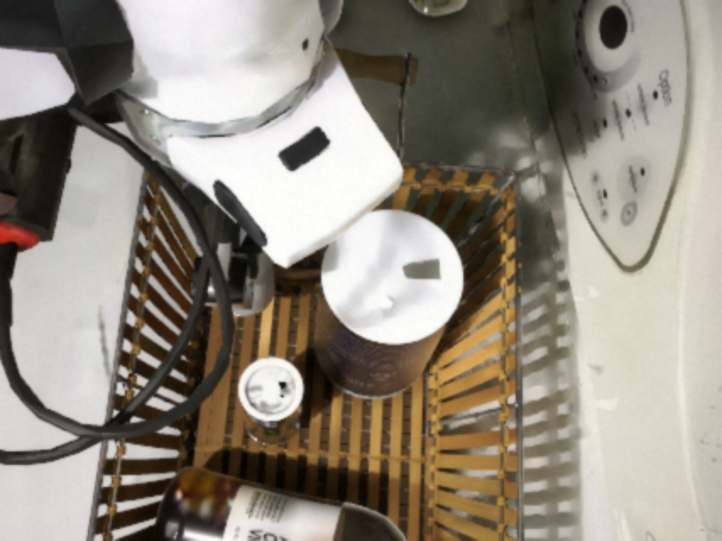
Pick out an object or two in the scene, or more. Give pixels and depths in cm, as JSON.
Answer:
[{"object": "shaker", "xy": [264, 381], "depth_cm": 57.5}, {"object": "dark canister", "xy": [361, 313], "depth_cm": 54.3}]

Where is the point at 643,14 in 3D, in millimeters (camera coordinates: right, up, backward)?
(200, 182, -663)

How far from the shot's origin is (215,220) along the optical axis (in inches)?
15.36

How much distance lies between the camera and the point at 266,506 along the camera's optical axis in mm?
570

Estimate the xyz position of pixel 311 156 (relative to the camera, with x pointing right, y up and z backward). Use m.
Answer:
(-0.019, 0.044, -0.357)

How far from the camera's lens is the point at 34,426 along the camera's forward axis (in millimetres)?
647

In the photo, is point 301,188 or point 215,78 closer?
point 215,78

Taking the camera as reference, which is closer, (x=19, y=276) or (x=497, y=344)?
(x=497, y=344)

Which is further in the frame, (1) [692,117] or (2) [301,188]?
(1) [692,117]

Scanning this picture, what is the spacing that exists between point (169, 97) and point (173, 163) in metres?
0.044

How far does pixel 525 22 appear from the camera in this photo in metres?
0.775

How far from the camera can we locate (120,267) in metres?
0.694

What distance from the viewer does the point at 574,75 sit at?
0.717 m

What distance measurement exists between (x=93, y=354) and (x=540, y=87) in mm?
405

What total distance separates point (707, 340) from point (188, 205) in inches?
15.14

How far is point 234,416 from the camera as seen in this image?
65.3 cm

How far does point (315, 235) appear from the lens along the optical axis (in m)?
0.357

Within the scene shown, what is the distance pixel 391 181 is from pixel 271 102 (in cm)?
5.8
